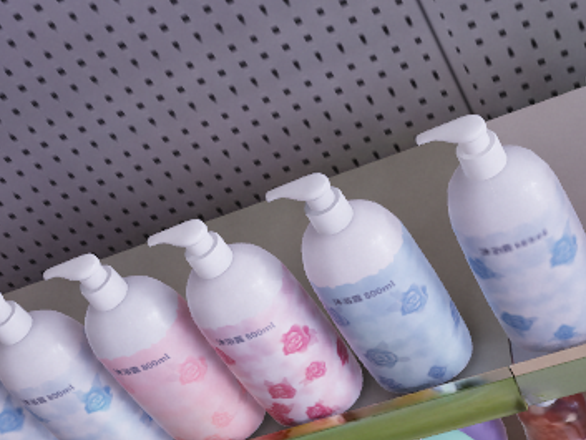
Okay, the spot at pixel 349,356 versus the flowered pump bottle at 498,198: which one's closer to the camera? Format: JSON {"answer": "flowered pump bottle at 498,198"}
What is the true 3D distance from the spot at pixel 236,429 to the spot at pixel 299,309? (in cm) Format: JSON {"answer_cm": 16.1}
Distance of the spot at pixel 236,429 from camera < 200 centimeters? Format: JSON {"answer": true}
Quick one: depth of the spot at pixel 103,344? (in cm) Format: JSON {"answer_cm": 95.5}
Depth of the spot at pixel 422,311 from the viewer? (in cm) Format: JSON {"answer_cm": 92.3}
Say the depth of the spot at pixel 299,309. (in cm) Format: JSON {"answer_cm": 94.3}
